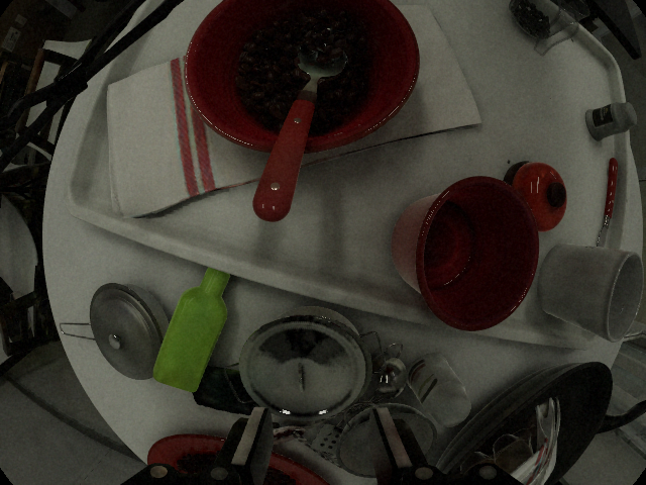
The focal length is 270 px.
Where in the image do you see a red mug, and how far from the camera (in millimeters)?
(472, 240), 213 millimeters

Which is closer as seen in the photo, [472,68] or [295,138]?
[295,138]

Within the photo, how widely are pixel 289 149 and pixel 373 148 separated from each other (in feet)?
0.318

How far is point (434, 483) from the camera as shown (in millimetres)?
49

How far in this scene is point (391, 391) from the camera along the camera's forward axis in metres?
0.205

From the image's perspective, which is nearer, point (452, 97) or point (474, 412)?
point (452, 97)

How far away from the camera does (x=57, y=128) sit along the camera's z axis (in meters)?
0.531

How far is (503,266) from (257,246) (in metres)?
0.190

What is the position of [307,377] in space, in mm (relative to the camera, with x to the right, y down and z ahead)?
(-12, 101, 186)

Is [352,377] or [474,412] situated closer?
[352,377]

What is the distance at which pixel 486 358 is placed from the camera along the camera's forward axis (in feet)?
0.756

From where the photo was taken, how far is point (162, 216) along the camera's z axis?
0.212 m

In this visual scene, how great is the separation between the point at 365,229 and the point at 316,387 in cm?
13.0

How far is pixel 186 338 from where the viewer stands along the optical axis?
7.45 inches

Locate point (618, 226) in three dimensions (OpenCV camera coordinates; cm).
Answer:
(38.1, -2.0, 19.9)

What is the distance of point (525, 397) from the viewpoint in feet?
0.598

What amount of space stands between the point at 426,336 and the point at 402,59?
0.759 ft

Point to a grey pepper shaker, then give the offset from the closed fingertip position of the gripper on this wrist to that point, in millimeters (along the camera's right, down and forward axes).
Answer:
(600, 129), offset (342, -217, 88)

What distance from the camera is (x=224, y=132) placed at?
15.1 centimetres
